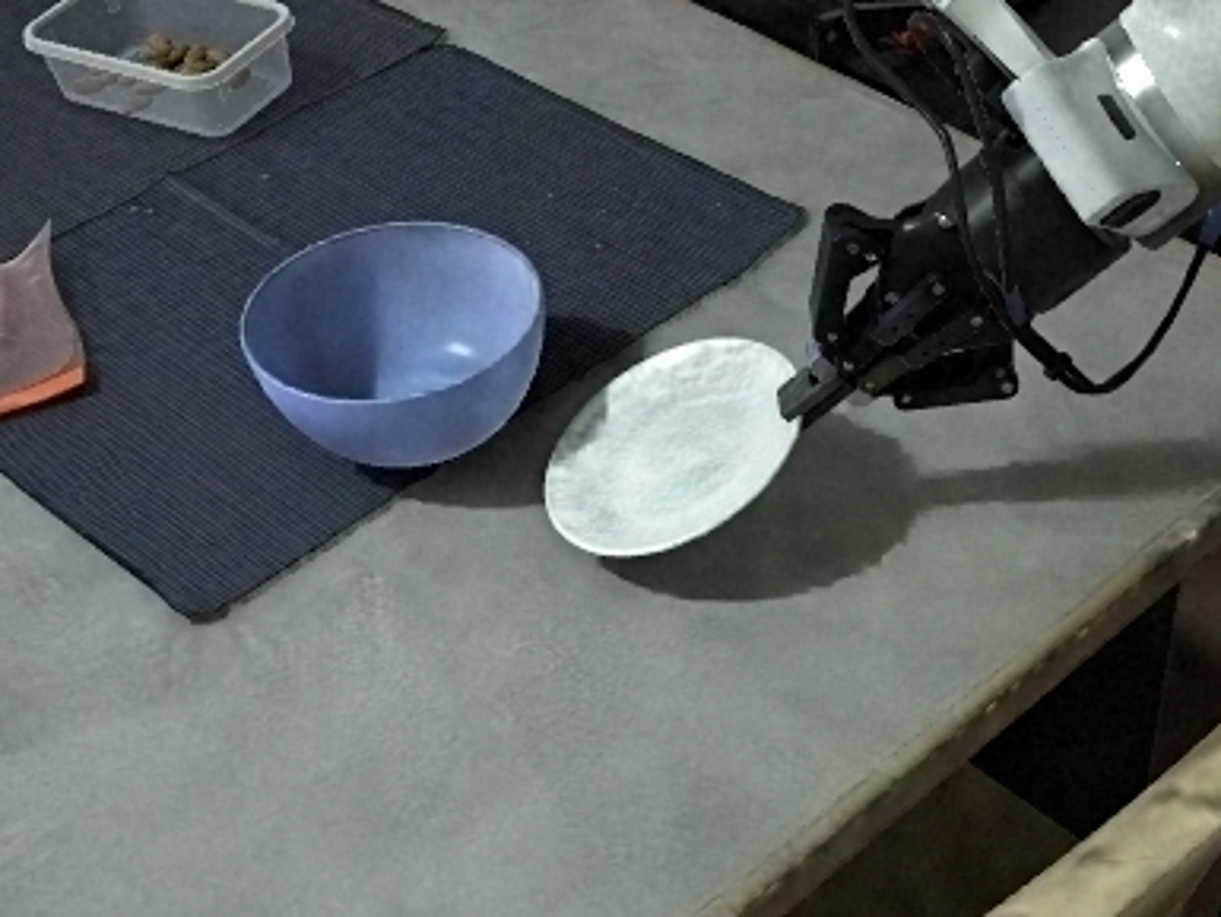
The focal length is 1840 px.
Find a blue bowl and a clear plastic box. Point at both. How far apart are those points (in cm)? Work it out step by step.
Blue bowl: pixel (334, 353), depth ≈ 97.8 cm
Clear plastic box: pixel (77, 42), depth ≈ 120.3 cm
Offset across the image ≈ 33.5 cm
Depth offset = 120.3 - 97.8 = 22.5 cm
Total distance = √(offset across the image² + depth offset²) = √(33.5² + 22.5²) = 40.4 cm
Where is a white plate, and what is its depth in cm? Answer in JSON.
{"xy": [610, 474], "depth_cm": 91.1}
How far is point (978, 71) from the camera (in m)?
0.829
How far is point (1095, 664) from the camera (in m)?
1.867
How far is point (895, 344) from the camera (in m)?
0.867
